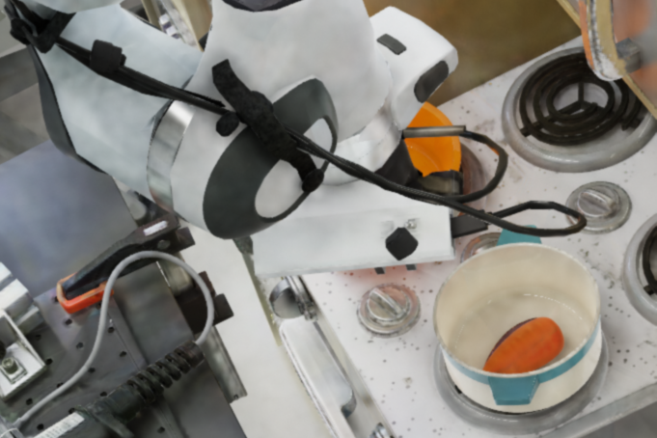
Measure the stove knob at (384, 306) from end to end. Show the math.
Real span ≈ 3.7 cm
Edge pixels: (365, 306), (410, 306)
Apparent span = 410 - 365 = 45 px
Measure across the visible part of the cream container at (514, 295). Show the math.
Real span ≈ 13.1 cm
Edge pixels: (458, 387), (582, 263)
Apparent span = √((582 - 458)² + (387 - 263)²) = 175 px
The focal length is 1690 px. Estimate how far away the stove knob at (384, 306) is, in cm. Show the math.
Depth = focal length × real span / apparent span = 1690 × 3.7 / 45 = 139.0 cm
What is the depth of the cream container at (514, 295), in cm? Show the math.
Depth = focal length × real span / apparent span = 1690 × 13.1 / 175 = 126.5 cm
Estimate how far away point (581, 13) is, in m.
1.067
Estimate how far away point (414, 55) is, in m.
1.111
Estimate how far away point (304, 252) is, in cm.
111.6
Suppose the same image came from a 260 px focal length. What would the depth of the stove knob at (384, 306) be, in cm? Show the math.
Depth = focal length × real span / apparent span = 260 × 3.7 / 45 = 21.4 cm
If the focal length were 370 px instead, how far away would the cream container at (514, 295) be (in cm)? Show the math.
Depth = focal length × real span / apparent span = 370 × 13.1 / 175 = 27.7 cm
